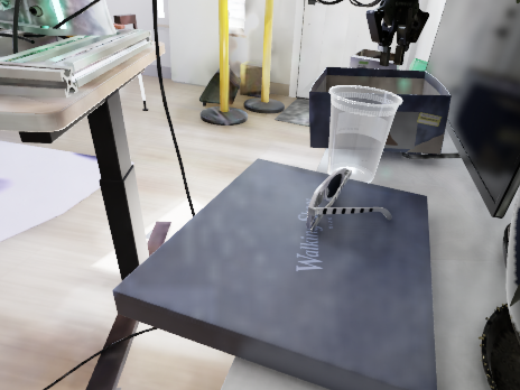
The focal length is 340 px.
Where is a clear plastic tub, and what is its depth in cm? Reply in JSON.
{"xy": [354, 113], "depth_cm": 50.6}
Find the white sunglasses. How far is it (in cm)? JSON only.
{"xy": [330, 185], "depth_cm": 44.6}
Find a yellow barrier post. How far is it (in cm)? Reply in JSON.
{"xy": [223, 1], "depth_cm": 224.3}
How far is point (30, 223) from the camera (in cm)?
131.5
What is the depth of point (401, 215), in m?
0.448
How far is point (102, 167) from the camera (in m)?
0.747
